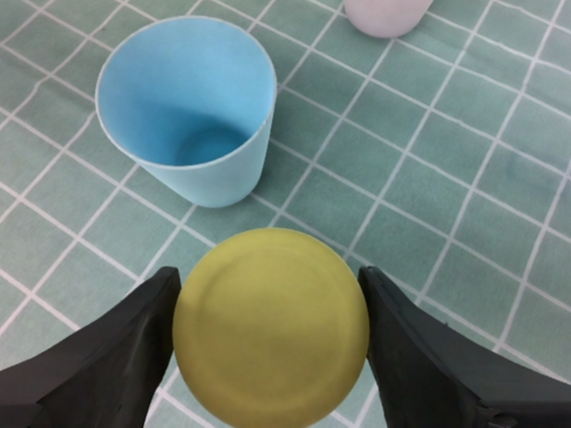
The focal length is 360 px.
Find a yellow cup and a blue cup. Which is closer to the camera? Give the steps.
Yellow cup: pixel (261, 313), depth: about 10.1 cm
Blue cup: pixel (150, 94), depth: about 18.5 cm
Comparison: 10.1 < 18.5
Closer to the camera: yellow cup
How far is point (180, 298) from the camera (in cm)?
10.3
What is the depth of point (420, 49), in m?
0.257
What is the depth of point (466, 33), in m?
0.263
